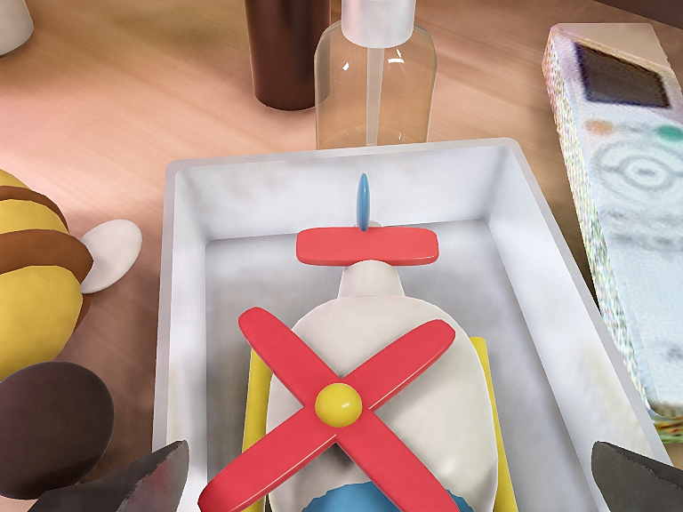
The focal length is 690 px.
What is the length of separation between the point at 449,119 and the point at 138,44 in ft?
0.500

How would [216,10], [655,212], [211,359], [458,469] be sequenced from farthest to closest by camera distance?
[216,10], [655,212], [211,359], [458,469]

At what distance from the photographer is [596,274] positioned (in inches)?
8.90

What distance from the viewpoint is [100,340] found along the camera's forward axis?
212mm

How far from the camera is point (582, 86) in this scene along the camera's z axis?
0.886 ft

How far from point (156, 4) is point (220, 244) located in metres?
0.177

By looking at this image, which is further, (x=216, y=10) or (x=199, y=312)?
(x=216, y=10)

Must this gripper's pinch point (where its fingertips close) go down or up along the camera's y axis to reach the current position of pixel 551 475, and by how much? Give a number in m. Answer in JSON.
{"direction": "down", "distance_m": 0.021}

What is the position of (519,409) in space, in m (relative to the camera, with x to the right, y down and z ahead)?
(0.050, 0.043, 0.194)

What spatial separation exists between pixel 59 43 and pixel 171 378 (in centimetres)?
22.4

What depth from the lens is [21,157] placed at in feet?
0.885

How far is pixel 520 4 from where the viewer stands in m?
0.353

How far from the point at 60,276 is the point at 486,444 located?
11.9 centimetres

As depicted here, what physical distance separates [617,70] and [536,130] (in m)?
0.039

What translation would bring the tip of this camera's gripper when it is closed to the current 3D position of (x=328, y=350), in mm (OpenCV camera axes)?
(-12, -17, 13)

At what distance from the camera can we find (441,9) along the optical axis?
0.349 m

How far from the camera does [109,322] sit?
21.7cm

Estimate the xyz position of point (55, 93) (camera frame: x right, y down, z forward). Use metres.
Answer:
(-0.124, -0.070, 0.298)

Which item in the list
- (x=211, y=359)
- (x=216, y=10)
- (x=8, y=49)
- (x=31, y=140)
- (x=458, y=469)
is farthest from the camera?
(x=216, y=10)

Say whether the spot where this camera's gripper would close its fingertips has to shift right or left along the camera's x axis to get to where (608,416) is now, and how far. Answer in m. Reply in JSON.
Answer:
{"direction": "right", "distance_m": 0.057}

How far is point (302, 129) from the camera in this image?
0.283m

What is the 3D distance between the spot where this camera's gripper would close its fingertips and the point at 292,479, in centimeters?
2.0

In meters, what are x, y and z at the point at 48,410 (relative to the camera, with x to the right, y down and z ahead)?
(-0.069, 0.036, 0.161)

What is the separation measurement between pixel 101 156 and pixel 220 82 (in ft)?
0.215

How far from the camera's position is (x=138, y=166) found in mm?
267

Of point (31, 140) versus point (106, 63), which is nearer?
point (31, 140)

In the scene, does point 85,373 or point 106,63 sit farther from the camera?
point 106,63
